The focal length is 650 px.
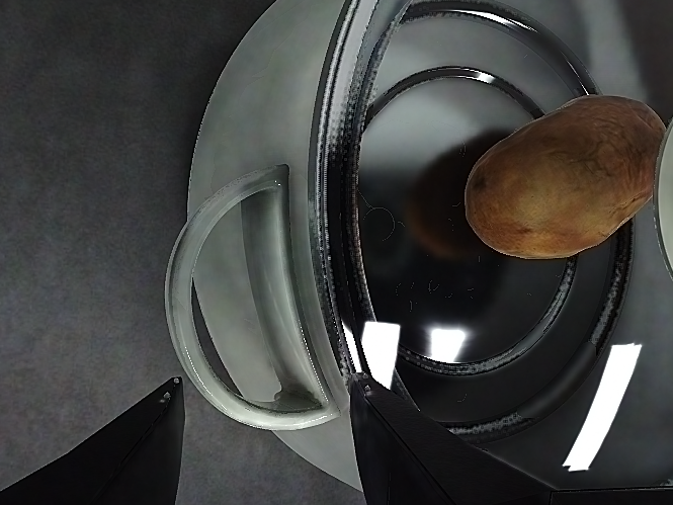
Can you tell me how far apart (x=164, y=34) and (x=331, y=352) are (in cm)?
17.8

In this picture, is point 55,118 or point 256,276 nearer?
point 256,276

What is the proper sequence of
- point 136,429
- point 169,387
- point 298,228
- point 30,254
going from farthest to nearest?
1. point 30,254
2. point 298,228
3. point 169,387
4. point 136,429

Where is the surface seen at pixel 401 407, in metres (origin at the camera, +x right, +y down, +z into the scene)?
(0.011, 0.027, 0.113)

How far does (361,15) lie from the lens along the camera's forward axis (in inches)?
6.34

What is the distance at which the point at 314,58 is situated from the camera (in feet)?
0.570

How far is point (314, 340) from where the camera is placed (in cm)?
17.5

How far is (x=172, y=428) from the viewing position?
11.3cm

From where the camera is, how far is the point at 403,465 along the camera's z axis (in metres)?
0.097

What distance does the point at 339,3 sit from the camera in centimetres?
17.4

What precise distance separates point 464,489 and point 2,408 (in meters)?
0.221

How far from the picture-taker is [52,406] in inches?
10.02

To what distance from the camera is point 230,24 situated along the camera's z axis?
0.292m

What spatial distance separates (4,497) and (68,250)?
0.635ft

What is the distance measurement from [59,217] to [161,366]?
0.249ft

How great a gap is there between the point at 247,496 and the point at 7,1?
0.762 feet

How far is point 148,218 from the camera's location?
0.898 ft

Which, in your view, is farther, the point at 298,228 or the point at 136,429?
the point at 298,228

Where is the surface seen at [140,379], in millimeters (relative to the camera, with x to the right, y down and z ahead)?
(-84, 54, 271)

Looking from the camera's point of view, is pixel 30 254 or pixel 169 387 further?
pixel 30 254

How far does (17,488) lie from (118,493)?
0.043ft

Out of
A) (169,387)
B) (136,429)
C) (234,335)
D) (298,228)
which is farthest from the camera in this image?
(234,335)

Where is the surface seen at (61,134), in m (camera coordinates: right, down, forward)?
(-0.112, -0.048, 0.258)
